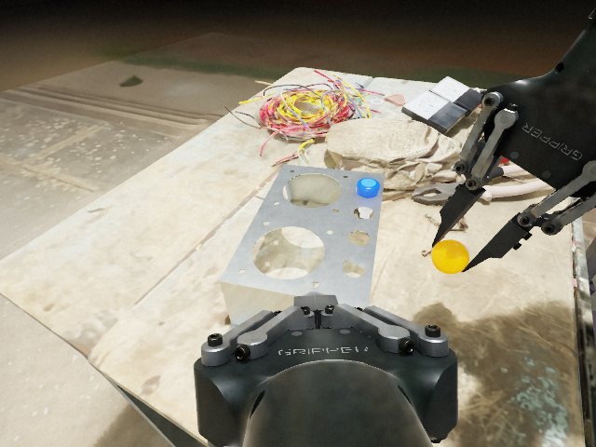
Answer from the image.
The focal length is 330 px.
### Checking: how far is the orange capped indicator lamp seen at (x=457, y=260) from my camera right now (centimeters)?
The orange capped indicator lamp seen at (x=457, y=260) sits about 25.2 cm away.

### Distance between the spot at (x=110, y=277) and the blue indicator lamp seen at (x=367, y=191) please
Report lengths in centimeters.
About 31.9 cm apart.

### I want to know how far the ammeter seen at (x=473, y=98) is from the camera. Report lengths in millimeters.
The camera is 634 mm from the ammeter seen at (x=473, y=98).

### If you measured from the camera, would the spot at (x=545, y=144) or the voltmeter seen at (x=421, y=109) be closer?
It looks like the spot at (x=545, y=144) is nearer.

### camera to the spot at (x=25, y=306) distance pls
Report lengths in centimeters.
Looks like 36.7 cm.

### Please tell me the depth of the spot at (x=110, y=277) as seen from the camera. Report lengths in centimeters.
The depth is 39.3 cm.

